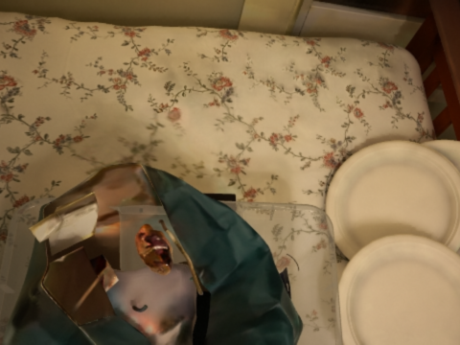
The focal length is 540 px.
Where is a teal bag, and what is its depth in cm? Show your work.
Pixel: (259, 306)
Edges: (31, 253), (271, 253)
Apparent size = 271 - 31 = 240 px
Physical size ~ 26.8 cm
Depth = focal length * physical size / apparent size = 540 * 26.8 / 240 = 60.3 cm
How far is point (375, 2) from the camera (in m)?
1.337
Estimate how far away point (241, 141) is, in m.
0.993
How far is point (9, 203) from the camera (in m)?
0.857
